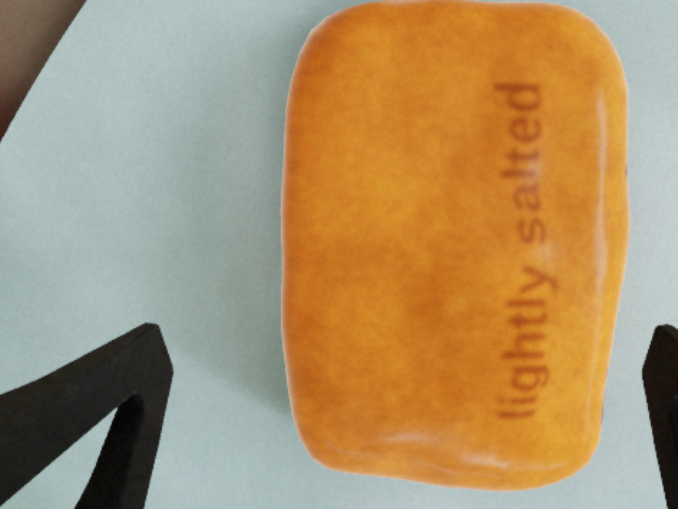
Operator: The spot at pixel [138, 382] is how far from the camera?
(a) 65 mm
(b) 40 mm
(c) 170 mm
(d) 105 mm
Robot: d
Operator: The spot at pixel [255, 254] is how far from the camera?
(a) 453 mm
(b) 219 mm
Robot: b
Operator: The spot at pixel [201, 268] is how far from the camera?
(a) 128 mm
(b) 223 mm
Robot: b
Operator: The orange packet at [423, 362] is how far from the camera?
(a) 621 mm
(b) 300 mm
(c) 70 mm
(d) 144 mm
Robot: d
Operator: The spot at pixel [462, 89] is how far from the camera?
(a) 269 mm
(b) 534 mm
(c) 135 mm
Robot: c
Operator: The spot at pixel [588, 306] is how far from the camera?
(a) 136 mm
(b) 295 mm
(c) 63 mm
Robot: a
